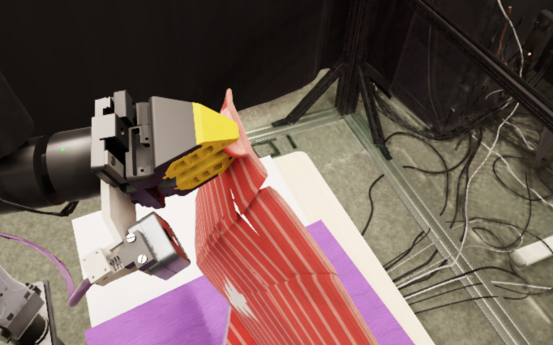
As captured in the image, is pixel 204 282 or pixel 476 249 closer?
pixel 204 282

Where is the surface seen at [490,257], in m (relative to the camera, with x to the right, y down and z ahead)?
(0.817, 0.325, 1.716)

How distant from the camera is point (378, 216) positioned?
1.83 metres

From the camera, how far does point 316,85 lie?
2.05 meters

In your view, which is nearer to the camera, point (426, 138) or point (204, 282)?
point (204, 282)

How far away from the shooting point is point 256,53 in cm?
199.8

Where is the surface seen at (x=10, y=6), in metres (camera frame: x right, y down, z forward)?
(-0.896, -0.563, 1.498)

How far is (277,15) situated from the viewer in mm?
1937

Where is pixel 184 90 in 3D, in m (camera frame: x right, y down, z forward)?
(-0.407, -0.365, 1.975)

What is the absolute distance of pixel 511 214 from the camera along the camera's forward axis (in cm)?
185.2

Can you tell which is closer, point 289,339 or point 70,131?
point 70,131

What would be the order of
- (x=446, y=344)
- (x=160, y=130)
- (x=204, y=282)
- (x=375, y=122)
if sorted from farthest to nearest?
1. (x=375, y=122)
2. (x=446, y=344)
3. (x=204, y=282)
4. (x=160, y=130)

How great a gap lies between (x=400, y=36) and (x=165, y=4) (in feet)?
3.46

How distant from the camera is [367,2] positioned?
174.0cm

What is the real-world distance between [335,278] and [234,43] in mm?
1704

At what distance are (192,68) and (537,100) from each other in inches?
51.63

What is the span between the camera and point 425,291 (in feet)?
5.31

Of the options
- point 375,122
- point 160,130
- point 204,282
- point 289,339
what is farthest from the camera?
point 375,122

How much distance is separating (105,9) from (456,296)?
5.307 feet

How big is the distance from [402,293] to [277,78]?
115.7 centimetres

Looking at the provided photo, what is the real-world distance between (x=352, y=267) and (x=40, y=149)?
0.62 metres

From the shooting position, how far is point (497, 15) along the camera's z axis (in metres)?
1.63

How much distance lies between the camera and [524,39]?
185.8 cm
